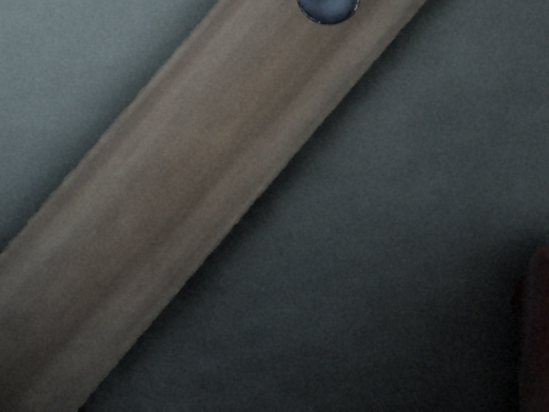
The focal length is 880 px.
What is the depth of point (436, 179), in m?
0.107
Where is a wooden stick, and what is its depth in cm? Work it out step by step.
Pixel: (252, 59)
Endpoints: (118, 117), (238, 221)
Apparent size = √((238 - 118)² + (221 - 117)²) = 159 px
Real size ≈ 1.8 cm
Distance = focal length · real size / apparent size = 880 · 1.8 / 159 = 10.0 cm
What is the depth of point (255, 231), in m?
0.107
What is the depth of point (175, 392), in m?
0.106
